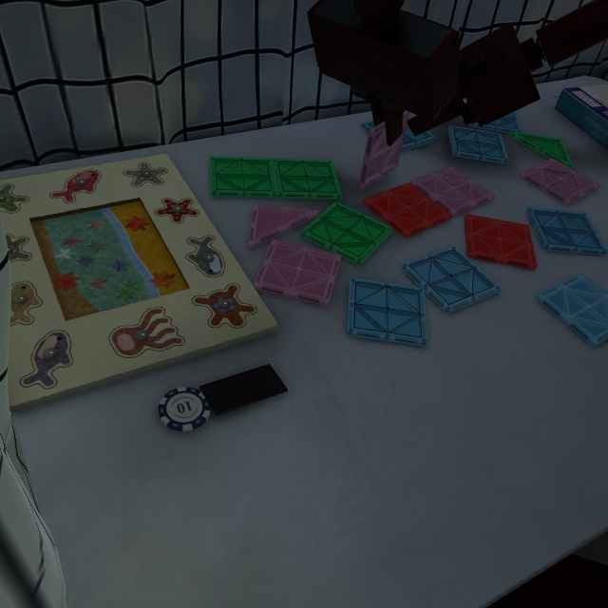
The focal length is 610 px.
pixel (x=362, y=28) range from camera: 21.8 inches
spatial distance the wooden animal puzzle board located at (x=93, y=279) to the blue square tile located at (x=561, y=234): 20.1 inches
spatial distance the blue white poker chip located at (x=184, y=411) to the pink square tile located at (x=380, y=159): 15.1 inches
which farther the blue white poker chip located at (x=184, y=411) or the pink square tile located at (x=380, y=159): the pink square tile
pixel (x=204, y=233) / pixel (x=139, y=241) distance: 2.6 inches
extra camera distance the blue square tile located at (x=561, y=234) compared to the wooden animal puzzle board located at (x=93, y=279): 5.3 inches
